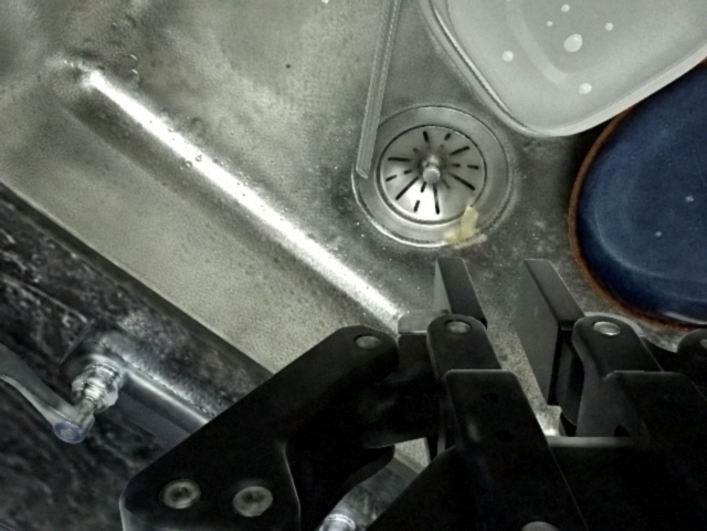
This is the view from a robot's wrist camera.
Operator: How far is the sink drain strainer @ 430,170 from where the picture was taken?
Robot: 473 mm
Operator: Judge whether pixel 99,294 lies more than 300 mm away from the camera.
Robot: yes
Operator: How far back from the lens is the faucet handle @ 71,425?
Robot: 359 mm
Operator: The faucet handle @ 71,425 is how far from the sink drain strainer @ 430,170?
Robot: 300 mm
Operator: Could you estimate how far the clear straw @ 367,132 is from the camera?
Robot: 443 mm
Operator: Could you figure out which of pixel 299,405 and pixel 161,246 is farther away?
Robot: pixel 161,246
